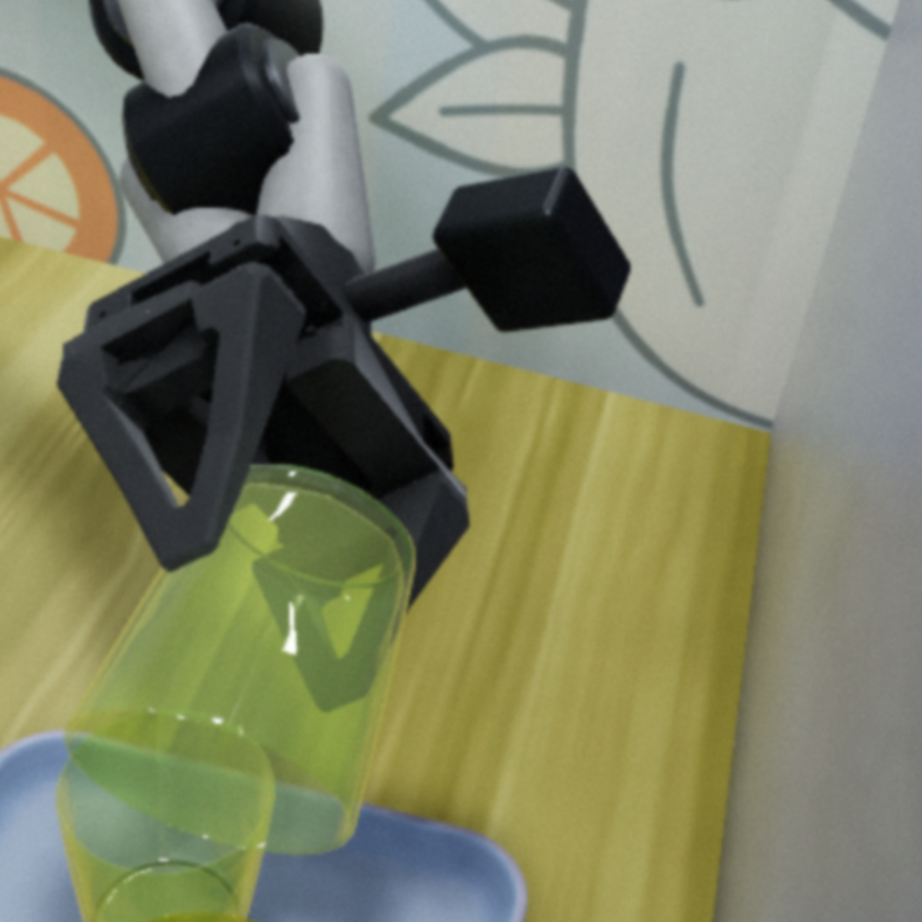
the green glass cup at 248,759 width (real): 6.3 cm
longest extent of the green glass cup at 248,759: 9.9 cm
